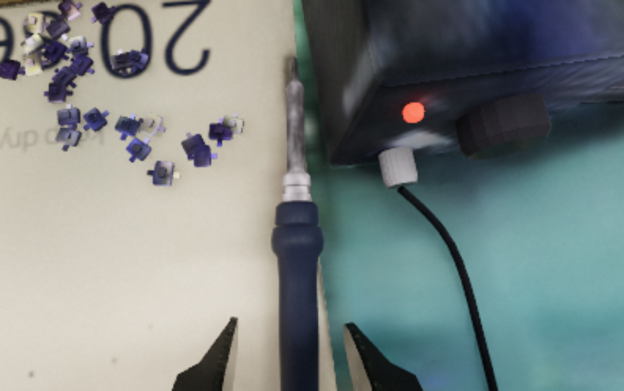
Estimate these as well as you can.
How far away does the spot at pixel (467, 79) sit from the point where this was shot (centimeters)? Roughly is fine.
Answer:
9 centimeters.
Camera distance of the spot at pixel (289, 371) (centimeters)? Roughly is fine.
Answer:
12 centimeters.
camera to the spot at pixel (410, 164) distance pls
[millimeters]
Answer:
143 millimeters.
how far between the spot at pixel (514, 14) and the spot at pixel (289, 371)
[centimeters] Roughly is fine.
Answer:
13 centimeters.
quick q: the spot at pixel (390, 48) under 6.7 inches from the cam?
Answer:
Yes.
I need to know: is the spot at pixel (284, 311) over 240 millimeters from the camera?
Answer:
No.
